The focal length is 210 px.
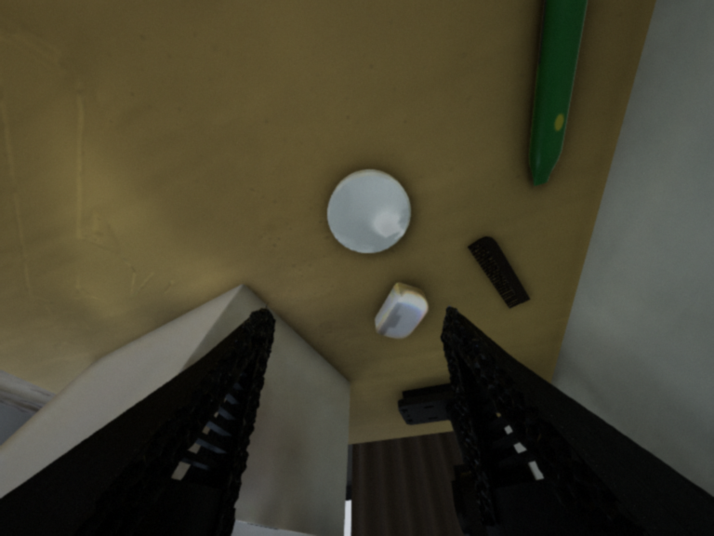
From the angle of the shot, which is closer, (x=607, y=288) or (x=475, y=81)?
(x=475, y=81)

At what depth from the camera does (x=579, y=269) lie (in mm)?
205

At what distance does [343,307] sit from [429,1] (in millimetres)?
228

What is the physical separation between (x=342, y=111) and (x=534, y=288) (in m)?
0.24

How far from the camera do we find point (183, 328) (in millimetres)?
202

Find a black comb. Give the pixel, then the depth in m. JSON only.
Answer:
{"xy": [507, 272], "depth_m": 0.203}

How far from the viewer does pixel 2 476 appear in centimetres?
15.1

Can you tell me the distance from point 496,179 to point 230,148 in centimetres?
19.7

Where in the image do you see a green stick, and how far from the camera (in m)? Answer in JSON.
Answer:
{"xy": [548, 90], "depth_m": 0.122}

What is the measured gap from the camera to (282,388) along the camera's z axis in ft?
0.68

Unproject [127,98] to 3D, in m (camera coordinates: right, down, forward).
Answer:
(-0.146, -0.108, 0.135)

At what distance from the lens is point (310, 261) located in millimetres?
203

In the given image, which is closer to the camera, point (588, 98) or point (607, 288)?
point (588, 98)

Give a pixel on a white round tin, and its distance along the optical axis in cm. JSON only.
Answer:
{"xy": [364, 214], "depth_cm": 16.0}

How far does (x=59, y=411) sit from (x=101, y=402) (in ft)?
0.33

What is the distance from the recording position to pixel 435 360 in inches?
11.39

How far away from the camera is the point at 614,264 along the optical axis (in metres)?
0.17

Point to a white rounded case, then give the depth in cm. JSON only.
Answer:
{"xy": [398, 323], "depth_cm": 21.2}

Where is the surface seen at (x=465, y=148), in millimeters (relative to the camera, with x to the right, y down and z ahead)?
(76, -84, 150)

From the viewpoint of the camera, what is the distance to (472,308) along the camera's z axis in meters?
0.23
